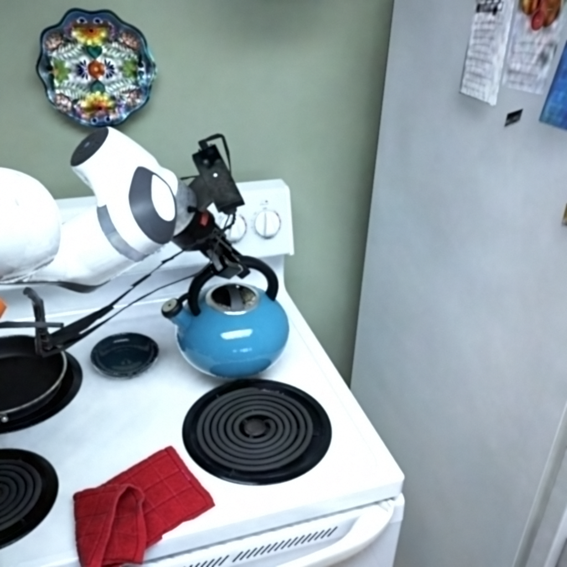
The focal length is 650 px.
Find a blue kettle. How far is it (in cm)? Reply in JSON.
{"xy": [251, 354], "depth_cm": 108.0}
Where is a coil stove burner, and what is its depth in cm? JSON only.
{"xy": [256, 429], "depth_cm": 106.6}
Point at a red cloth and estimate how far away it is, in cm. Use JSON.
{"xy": [132, 509], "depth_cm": 90.9}
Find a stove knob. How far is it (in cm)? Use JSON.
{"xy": [263, 225], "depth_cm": 132.8}
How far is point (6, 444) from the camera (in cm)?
103.3
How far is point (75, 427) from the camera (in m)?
1.07
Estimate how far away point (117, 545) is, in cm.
84.5
